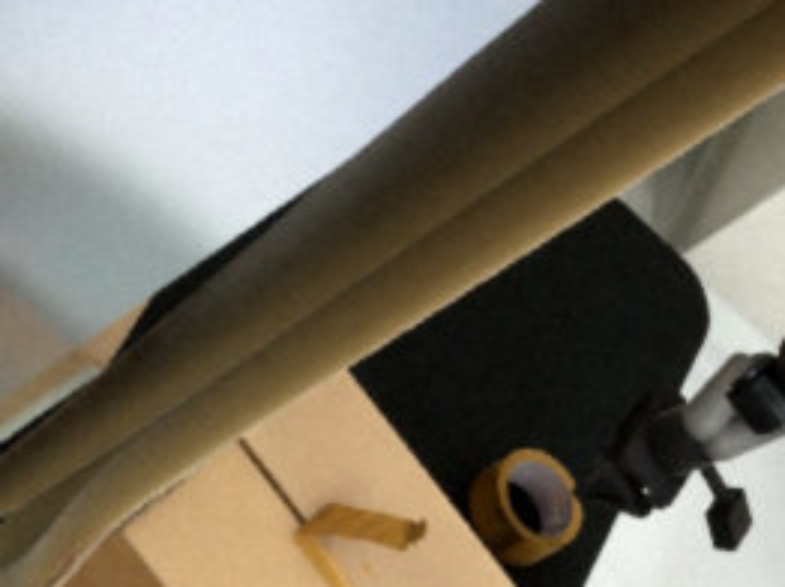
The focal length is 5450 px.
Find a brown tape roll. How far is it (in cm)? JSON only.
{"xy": [483, 516], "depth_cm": 489.2}
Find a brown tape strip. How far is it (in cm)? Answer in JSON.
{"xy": [322, 519], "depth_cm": 443.3}
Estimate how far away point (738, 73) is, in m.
3.231
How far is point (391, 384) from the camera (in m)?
4.907
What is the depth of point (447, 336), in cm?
497.2
